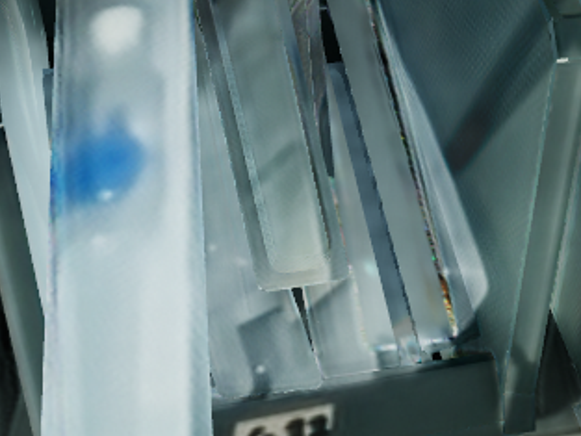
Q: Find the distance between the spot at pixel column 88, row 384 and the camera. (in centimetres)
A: Approximately 16.0 centimetres.
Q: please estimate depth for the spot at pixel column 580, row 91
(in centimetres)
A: About 24.0 centimetres from the camera.
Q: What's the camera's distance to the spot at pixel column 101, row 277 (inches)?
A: About 6.6 inches.
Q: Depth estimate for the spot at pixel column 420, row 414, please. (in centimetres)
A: Depth: 27.1 centimetres.
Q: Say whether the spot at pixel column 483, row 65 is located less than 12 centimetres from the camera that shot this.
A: No.
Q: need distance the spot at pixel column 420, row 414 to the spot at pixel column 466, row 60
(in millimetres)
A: It's about 94 millimetres.
